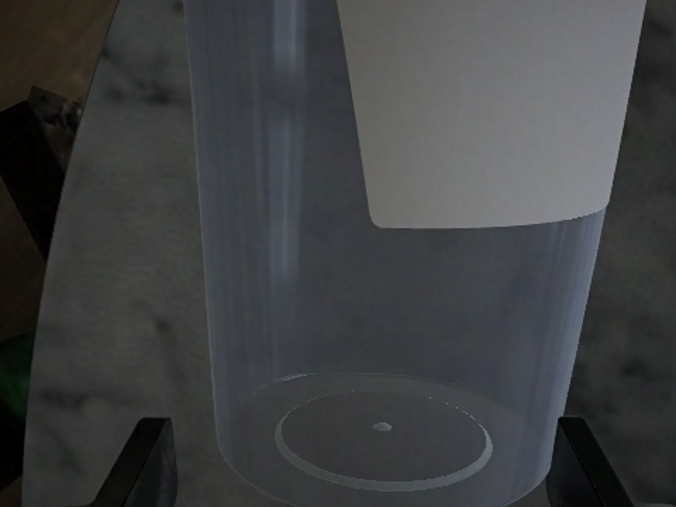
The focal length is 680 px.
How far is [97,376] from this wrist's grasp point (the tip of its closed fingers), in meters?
0.097

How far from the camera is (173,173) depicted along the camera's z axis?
0.213 meters

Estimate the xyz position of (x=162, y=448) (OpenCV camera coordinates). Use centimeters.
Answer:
(-3.7, 4.2, 14.7)

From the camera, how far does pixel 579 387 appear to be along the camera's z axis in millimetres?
216

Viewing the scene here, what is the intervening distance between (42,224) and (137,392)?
0.699 meters

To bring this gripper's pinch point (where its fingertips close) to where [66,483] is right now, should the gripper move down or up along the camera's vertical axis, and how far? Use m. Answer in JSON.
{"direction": "down", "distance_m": 0.033}

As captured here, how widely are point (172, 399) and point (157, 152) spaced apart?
0.256 feet

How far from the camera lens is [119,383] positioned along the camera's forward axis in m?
0.219

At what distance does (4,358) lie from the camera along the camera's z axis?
1.865 ft

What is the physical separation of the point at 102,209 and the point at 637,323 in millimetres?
172

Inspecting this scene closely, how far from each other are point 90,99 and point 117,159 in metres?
0.020

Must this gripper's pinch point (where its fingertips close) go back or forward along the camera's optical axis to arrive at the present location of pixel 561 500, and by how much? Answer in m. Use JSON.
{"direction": "back", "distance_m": 0.026}

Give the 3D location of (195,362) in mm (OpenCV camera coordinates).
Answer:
(-45, 35, 218)

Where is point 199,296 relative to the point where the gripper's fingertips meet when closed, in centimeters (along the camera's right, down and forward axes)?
(-5.0, -2.8, 4.8)

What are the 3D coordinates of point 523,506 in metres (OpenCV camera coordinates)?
(0.060, 0.082, 0.220)

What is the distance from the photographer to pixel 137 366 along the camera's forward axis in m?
0.218

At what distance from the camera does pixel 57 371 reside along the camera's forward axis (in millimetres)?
219

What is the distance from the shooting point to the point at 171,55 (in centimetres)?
21.0

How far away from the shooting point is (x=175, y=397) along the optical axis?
0.219m

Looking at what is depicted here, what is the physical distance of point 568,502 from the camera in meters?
0.138

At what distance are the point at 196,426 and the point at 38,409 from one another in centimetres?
5.0

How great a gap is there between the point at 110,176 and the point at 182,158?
23mm
